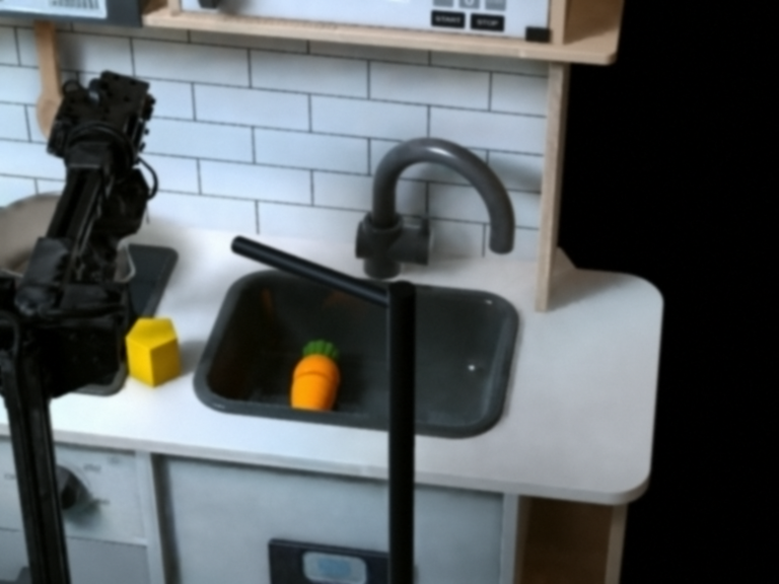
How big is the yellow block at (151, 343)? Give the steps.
True size ≈ 5.4 cm
Edge pixels: (149, 318), (157, 387)
Size in pixels = √((157 − 149)² + (387 − 318)²) = 69 px
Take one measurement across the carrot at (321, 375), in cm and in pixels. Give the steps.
True size ≈ 3.8 cm
Edge pixels: (294, 372), (339, 377)
Size in pixels = √((339 − 294)² + (377 − 372)²) = 45 px
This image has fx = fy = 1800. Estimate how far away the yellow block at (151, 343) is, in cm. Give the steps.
Distance = focal length × true size / size in pixels = 1800 × 5.4 / 69 = 140.9 cm
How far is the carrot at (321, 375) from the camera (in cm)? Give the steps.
Distance = focal length × true size / size in pixels = 1800 × 3.8 / 45 = 152.0 cm
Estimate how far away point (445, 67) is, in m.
1.44
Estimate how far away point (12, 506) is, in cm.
145.1
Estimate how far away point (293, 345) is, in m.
1.54
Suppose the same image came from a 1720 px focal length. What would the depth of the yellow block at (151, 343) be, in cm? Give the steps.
Distance = focal length × true size / size in pixels = 1720 × 5.4 / 69 = 134.6 cm
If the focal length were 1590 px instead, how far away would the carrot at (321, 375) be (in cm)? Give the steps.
Distance = focal length × true size / size in pixels = 1590 × 3.8 / 45 = 134.3 cm
